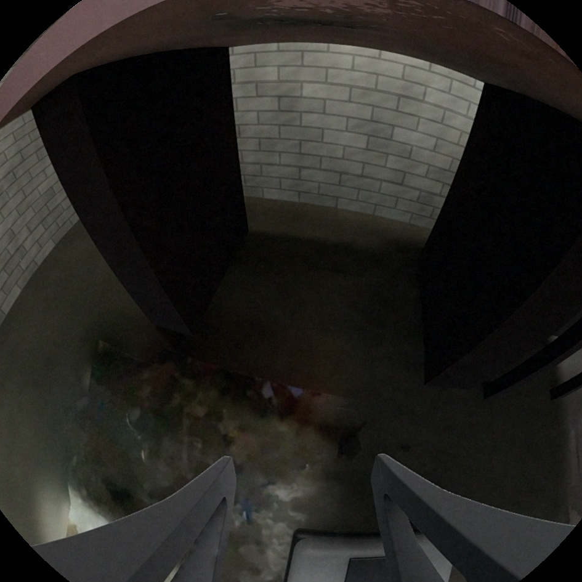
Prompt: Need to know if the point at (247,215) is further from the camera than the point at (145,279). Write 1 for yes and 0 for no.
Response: 1

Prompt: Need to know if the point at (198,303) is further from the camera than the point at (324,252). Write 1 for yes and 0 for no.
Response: 0

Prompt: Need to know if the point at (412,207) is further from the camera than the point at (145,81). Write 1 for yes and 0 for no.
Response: 1

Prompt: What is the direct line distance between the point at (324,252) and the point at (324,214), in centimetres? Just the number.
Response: 35

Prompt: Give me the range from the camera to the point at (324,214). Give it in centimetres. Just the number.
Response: 147

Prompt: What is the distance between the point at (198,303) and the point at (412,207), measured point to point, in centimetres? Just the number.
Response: 130

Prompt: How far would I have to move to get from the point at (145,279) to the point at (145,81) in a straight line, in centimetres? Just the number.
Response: 57

